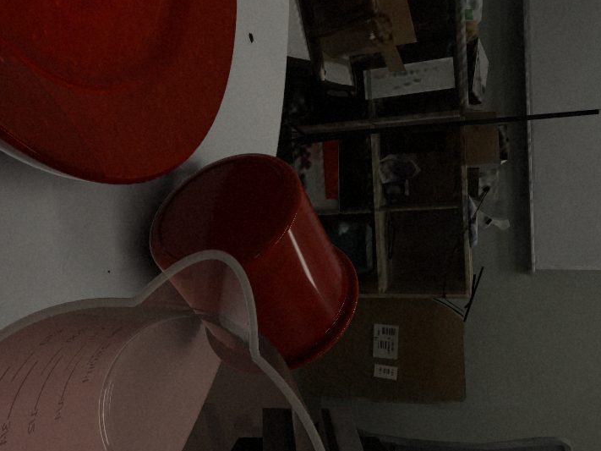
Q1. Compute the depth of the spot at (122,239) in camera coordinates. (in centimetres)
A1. About 27 centimetres

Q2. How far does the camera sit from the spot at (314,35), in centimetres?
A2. About 172 centimetres

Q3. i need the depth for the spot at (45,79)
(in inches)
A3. About 7 inches

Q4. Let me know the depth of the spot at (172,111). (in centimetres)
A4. About 26 centimetres

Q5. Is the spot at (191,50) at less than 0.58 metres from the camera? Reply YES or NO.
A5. YES

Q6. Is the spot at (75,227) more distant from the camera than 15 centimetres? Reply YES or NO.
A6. YES

